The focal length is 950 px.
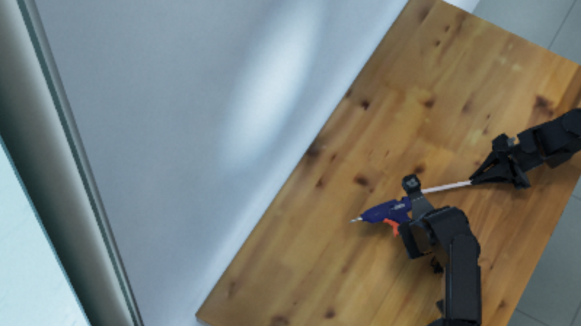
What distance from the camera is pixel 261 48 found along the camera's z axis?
4.541 ft

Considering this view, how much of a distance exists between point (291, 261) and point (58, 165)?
84.0 cm

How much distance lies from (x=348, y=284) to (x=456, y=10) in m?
0.692

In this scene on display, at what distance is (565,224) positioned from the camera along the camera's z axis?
2.618 metres

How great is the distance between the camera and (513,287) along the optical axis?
1749 mm

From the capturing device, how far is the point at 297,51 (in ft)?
5.072

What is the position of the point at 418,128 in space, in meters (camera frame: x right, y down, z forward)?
(0.259, -0.069, 1.920)

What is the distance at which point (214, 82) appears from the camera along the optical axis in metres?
1.282

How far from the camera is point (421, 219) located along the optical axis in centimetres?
159.7

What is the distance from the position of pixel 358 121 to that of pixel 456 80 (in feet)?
0.764

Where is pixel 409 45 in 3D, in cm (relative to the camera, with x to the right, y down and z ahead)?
(25.4, -24.9, 202.3)

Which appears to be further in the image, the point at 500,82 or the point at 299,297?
the point at 500,82

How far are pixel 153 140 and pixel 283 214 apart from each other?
2.167ft

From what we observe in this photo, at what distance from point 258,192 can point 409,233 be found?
0.938 ft

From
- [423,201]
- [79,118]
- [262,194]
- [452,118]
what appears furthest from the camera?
[452,118]

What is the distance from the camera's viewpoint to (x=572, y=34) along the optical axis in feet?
9.685

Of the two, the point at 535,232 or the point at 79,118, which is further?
the point at 535,232

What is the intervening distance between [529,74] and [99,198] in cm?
115.2

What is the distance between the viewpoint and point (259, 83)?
1.451 m

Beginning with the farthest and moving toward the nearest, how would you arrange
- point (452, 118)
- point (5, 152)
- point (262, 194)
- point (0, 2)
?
point (452, 118) > point (262, 194) > point (5, 152) > point (0, 2)

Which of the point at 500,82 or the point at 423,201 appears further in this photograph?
the point at 500,82

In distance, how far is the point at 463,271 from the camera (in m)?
1.481

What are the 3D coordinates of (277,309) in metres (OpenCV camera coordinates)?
(-0.023, 0.264, 1.724)
